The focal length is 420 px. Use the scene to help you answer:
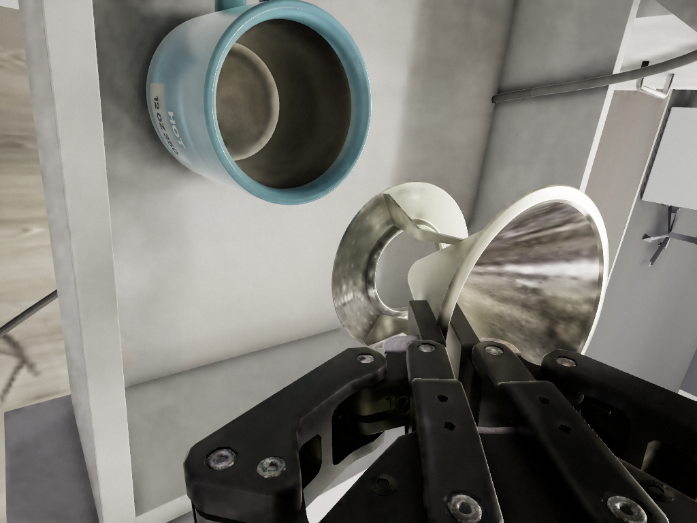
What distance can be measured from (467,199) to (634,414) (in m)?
0.33

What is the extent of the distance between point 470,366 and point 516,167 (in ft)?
1.01

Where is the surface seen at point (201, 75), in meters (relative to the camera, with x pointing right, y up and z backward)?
(-0.054, 0.068, -0.154)

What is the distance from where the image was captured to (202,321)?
276mm

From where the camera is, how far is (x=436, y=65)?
0.33 m

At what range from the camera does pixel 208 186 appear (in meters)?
0.25

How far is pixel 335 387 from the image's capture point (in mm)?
103

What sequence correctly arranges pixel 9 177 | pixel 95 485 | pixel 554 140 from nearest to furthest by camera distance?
pixel 95 485, pixel 554 140, pixel 9 177

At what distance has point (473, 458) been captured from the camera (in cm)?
7.5

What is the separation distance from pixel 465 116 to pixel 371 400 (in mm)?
323

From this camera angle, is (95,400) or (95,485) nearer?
(95,400)

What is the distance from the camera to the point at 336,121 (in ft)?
0.70

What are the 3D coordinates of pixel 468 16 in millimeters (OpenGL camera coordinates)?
(97, 197, -336)

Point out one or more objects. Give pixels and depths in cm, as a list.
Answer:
- blue mug (288,138): 23.9 cm

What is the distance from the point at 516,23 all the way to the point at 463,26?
66 millimetres

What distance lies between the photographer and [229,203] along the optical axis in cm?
26.1

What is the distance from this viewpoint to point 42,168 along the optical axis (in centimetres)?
19.4

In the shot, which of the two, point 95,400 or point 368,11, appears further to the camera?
point 368,11
